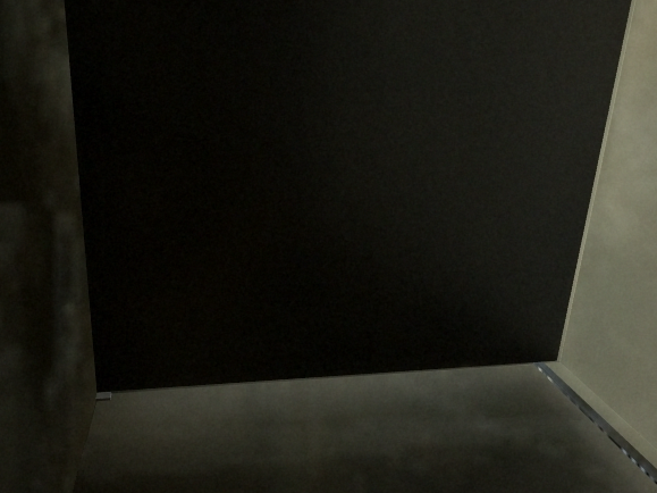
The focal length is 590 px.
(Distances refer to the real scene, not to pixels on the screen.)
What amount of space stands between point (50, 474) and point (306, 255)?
0.338m

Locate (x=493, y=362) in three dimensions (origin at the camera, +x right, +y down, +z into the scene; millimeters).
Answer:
(222, 157, 796)

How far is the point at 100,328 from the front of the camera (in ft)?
2.168

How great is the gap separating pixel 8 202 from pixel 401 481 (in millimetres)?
434

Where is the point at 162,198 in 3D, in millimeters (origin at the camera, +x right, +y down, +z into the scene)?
(-177, -51, 626)

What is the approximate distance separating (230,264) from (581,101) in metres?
0.451

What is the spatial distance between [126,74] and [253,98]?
0.127 meters

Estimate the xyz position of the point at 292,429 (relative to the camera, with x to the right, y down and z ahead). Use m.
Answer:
(-0.040, 0.202, 0.650)

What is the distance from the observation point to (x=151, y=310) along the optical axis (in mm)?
667

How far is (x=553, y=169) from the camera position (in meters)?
0.715

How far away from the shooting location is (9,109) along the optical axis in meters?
0.377

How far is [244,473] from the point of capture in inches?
22.93

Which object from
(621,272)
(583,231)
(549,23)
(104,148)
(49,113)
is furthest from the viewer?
(583,231)

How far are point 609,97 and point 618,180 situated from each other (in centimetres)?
9.9

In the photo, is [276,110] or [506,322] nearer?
[276,110]

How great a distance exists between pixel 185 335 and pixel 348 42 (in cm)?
37.6

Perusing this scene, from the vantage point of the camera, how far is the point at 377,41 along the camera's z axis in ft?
2.028

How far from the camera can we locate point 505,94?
669 mm

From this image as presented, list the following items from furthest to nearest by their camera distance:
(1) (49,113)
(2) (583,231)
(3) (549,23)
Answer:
(2) (583,231), (3) (549,23), (1) (49,113)

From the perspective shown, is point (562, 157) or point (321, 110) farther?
point (562, 157)

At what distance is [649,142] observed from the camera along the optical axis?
0.653 metres

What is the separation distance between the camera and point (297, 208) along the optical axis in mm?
662
